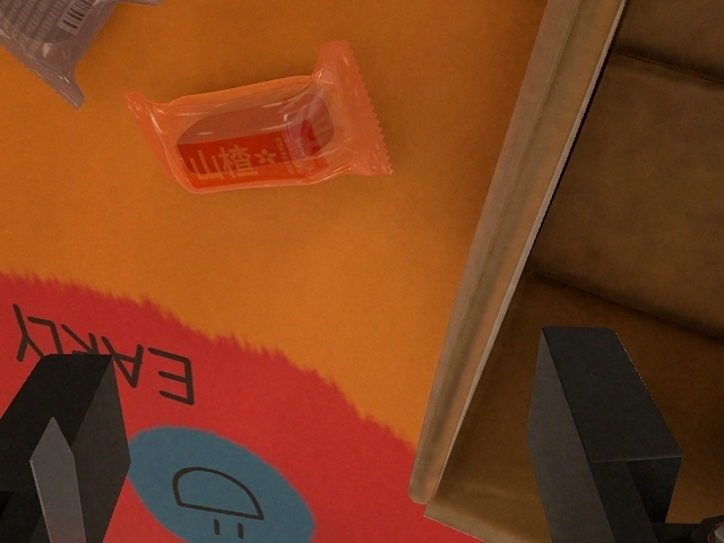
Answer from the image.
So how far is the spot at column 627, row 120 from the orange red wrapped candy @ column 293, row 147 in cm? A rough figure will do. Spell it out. nine centimetres
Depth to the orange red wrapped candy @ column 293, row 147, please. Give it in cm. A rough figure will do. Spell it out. twenty-two centimetres
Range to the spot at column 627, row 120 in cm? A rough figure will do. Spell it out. twenty centimetres
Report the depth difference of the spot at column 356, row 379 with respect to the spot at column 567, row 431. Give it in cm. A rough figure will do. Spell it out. twenty-two centimetres
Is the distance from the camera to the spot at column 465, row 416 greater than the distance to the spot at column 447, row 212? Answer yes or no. no
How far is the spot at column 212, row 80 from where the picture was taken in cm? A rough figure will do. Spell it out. twenty-five centimetres
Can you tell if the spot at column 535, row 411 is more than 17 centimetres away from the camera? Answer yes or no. no
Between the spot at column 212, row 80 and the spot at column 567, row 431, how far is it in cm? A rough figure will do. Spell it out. twenty centimetres
